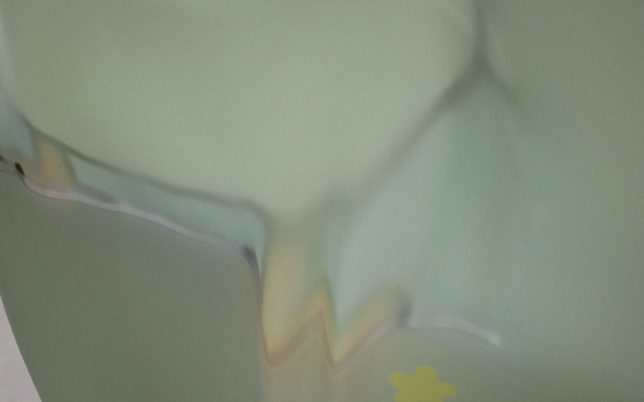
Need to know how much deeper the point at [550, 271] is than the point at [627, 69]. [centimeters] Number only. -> 8.0
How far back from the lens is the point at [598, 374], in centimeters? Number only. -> 38.1
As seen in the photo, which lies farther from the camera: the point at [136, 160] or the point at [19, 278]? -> point at [19, 278]
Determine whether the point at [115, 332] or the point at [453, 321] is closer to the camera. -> point at [453, 321]
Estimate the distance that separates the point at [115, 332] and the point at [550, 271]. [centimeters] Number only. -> 36.5
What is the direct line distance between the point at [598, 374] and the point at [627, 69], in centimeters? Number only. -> 16.2
